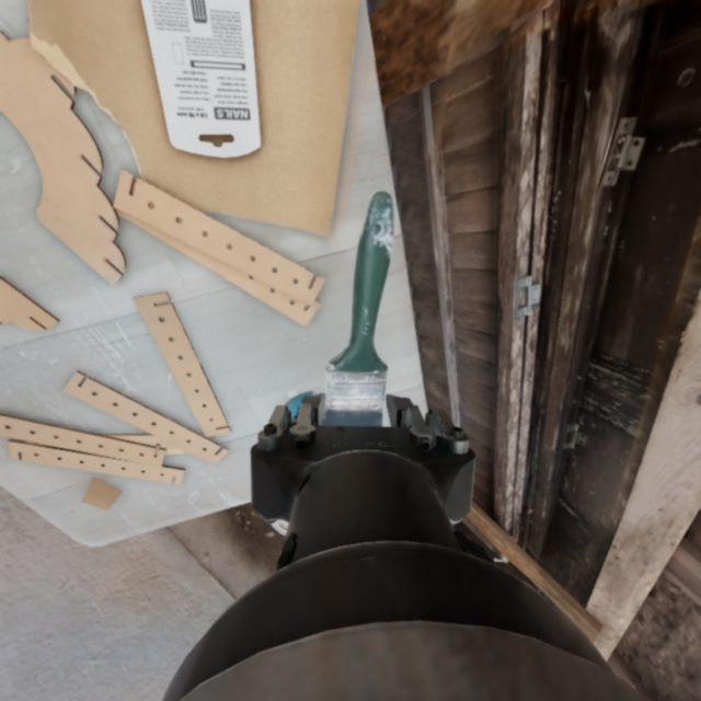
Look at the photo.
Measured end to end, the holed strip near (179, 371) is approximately 19.7 cm.
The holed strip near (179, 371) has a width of 3.7 cm.
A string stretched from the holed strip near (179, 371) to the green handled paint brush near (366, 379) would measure 24.7 cm.
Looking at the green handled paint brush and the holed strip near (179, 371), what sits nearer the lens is the green handled paint brush.
